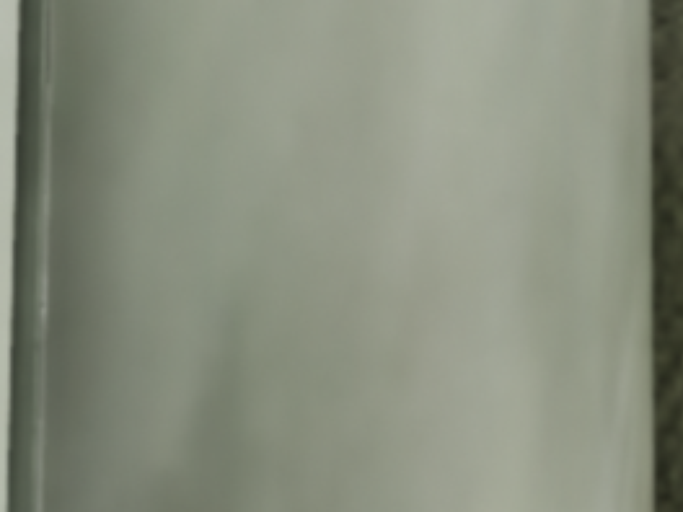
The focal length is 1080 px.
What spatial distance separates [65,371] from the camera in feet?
0.506

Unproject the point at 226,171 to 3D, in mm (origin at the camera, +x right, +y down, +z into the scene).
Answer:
(-20, -15, 197)

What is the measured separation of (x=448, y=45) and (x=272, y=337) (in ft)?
0.498

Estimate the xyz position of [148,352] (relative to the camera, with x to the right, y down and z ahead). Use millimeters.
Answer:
(-29, 15, 174)

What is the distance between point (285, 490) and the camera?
0.220 meters

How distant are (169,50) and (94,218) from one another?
0.035m

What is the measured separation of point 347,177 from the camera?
253 mm

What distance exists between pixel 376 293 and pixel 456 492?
9.8 cm

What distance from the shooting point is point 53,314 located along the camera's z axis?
5.97 inches

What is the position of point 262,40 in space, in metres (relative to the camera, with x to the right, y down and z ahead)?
(-0.015, -0.042, 0.211)

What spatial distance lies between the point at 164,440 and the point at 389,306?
4.37 inches

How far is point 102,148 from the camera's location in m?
0.162

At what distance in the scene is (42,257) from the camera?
5.93 inches

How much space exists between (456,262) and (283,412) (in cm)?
13.4

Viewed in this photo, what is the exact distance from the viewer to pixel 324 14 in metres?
0.240

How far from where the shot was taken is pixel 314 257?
23.4 cm

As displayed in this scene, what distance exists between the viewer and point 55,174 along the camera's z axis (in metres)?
0.152
